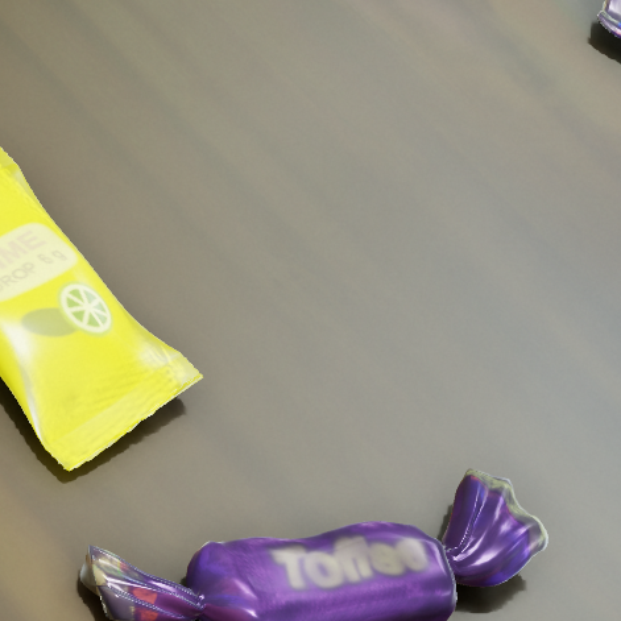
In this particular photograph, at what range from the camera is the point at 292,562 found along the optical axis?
0.696 metres

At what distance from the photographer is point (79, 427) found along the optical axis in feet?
2.314

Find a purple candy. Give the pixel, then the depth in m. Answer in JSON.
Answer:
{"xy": [318, 583], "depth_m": 0.695}

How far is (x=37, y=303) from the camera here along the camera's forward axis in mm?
711

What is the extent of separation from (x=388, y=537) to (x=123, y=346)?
5.8cm

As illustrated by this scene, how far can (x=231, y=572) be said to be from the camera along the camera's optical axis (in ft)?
2.259

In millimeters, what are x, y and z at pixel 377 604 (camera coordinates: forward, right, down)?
(699, 12, 51)

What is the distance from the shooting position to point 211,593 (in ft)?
2.255

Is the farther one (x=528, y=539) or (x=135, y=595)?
(x=528, y=539)

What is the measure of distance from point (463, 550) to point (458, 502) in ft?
0.041

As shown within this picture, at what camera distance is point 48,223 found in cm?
72.8

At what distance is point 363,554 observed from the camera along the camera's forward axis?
27.77 inches

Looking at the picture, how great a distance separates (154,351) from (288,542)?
46 mm

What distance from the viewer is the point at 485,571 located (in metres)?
0.720

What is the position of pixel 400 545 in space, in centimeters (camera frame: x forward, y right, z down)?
(71.0, 1.6, 4.1)

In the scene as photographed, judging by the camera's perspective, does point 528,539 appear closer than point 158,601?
No
